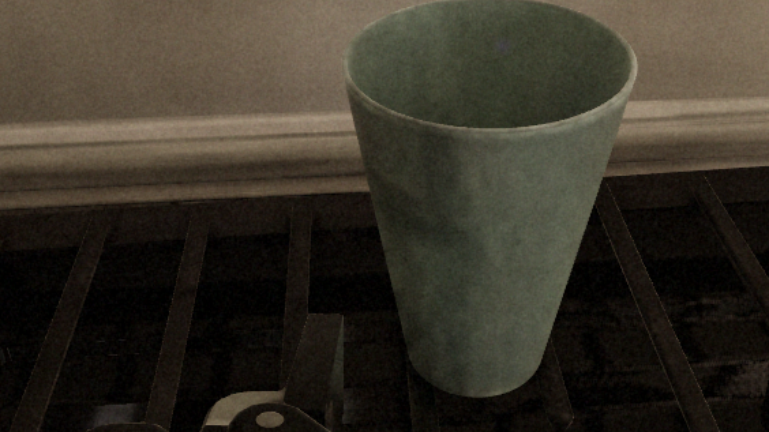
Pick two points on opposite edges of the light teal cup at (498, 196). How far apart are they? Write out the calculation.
Real span ≈ 7.5 cm
Edge pixels: (360, 150), (586, 226)
Span in pixels = √((586 − 360)² + (226 − 150)²) = 238 px
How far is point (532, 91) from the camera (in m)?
0.288
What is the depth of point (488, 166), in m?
0.218
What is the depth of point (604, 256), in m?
0.417
